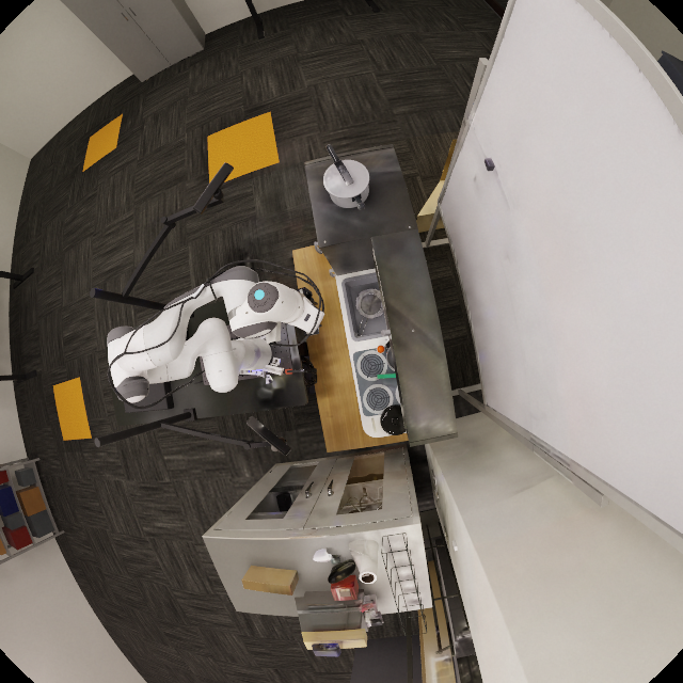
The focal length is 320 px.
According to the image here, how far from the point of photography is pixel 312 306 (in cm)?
78.6

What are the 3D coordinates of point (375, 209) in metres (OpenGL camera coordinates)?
(0.098, 0.383, -0.864)

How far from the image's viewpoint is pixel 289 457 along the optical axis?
2.06 metres

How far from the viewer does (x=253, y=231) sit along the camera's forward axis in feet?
7.03

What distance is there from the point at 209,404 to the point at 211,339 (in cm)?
58.2

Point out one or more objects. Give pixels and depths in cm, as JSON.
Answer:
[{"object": "pressure cooker lid", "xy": [353, 185], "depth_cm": 77.9}, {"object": "paper roll", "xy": [369, 553], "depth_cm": 90.2}]

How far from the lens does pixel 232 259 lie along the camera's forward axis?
2157mm

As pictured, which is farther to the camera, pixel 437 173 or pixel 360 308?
pixel 437 173

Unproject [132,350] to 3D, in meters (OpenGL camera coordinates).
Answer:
(-0.496, -0.022, -0.640)

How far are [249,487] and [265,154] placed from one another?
2.56 m

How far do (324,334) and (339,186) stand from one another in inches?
42.29

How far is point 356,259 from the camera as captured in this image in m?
1.07

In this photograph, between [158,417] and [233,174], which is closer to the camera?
[158,417]

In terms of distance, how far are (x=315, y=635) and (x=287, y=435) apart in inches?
54.52

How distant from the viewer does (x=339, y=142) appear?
2.08 meters

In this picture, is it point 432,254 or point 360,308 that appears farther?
point 432,254

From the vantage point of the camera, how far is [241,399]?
1.39m

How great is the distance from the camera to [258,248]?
2132 millimetres
